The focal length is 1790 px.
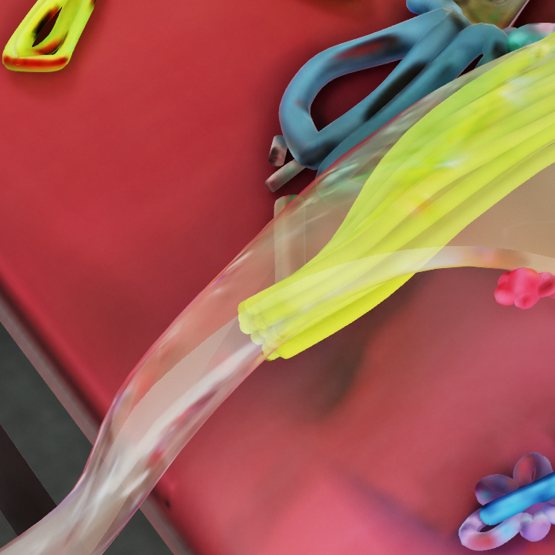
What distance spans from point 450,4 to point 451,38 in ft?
0.059

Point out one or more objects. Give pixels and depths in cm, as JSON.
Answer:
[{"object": "blue handled scissors", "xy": [429, 60], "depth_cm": 68.4}, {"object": "clear plastic sleeve", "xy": [436, 199], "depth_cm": 57.3}]

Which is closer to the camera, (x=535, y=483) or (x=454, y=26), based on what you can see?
(x=535, y=483)

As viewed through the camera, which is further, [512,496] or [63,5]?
[63,5]

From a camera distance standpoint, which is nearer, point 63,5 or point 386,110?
point 386,110

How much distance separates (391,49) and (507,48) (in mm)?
45

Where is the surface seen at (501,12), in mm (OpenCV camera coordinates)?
(88, -103, 701)

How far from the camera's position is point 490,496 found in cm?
56.9

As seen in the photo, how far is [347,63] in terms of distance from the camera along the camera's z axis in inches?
27.16

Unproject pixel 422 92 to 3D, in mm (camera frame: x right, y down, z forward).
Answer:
(54, -69, 671)

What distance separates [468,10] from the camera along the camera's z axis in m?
0.702

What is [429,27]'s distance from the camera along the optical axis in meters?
0.694

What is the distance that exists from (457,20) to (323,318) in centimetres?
16.6

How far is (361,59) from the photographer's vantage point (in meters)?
0.691

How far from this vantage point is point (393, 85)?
2.215 ft

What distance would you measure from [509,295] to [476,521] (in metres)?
0.073

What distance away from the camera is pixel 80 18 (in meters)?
0.716

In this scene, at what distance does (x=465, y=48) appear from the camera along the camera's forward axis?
2.246ft
